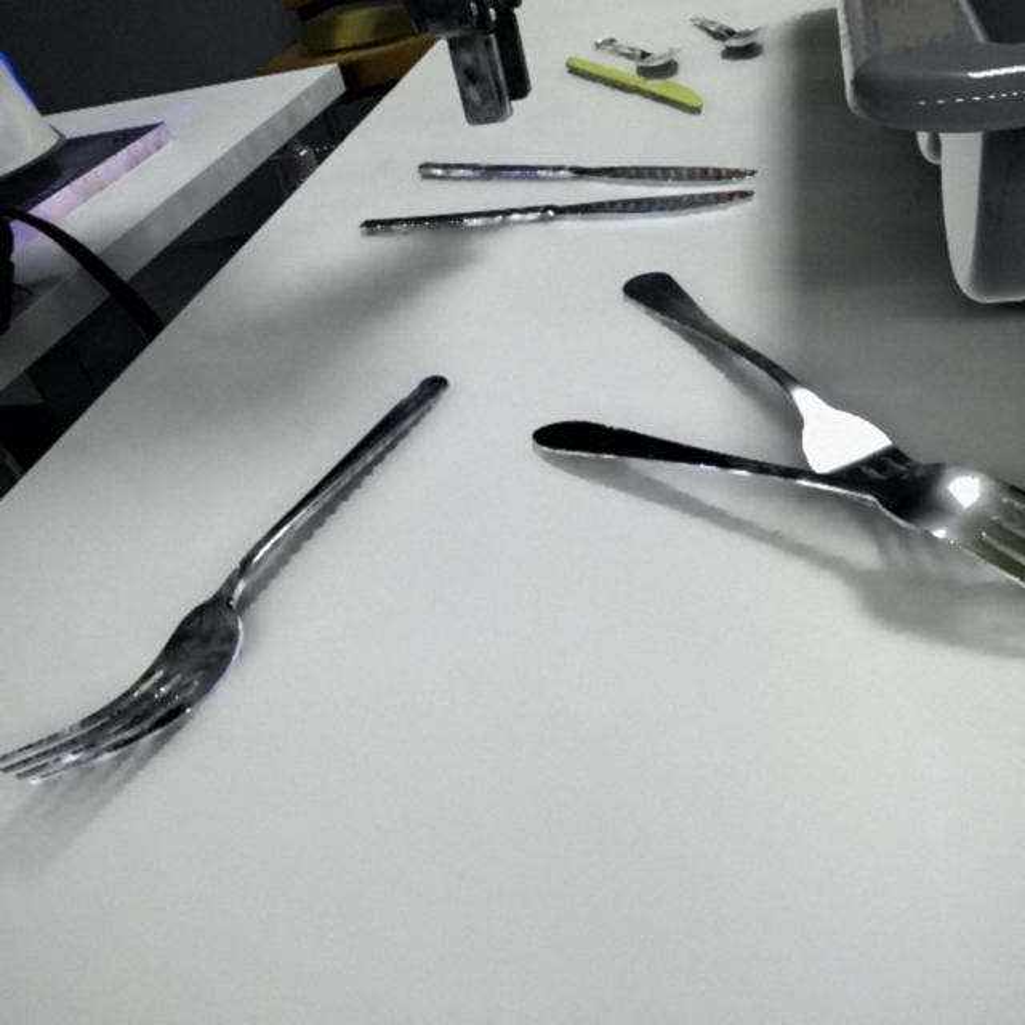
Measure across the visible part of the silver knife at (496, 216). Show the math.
Actual span ≈ 21.0 cm
Endpoints: (359, 227), (746, 197)
Apparent span = √((746 − 359)² + (227 − 197)²) = 388 px
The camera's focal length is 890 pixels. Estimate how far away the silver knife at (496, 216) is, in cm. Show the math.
Depth = focal length × actual span / apparent span = 890 × 21.0 / 388 = 48.2 cm
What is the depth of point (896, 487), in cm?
22.6
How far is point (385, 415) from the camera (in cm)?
33.9
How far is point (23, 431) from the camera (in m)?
1.04
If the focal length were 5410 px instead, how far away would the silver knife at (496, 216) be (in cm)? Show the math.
Depth = focal length × actual span / apparent span = 5410 × 21.0 / 388 = 292.8 cm
